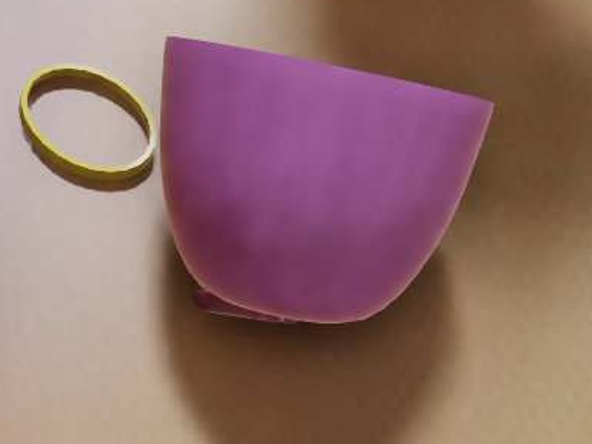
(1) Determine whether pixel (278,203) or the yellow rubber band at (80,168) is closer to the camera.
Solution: Pixel (278,203).
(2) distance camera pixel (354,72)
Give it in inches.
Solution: 5.1 inches.
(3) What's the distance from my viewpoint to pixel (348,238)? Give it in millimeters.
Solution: 135 millimeters.
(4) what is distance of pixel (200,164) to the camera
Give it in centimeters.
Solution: 13.6 centimeters.
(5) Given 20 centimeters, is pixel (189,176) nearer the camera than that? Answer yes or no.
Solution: Yes.
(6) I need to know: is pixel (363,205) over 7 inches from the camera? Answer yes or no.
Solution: No.
